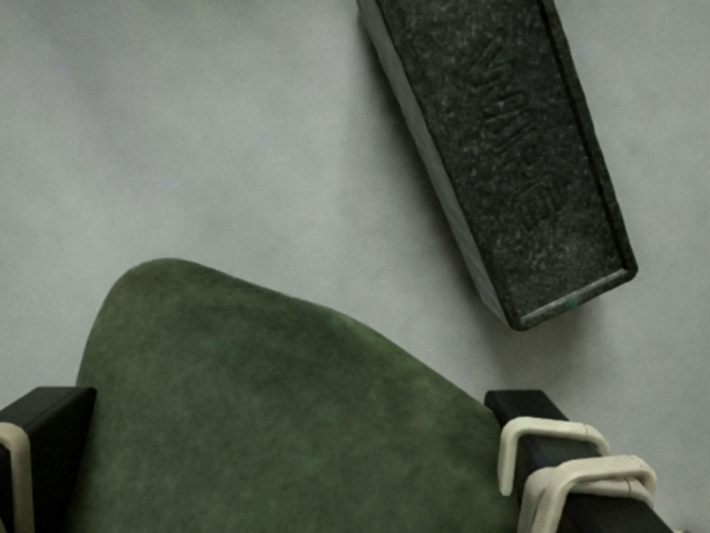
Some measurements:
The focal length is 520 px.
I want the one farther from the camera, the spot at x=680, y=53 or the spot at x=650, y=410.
The spot at x=650, y=410 sits farther back.
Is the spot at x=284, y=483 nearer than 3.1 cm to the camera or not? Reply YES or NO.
NO
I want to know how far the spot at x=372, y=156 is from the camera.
Approximately 18.9 cm.
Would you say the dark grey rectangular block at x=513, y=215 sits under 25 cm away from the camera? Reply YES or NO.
YES
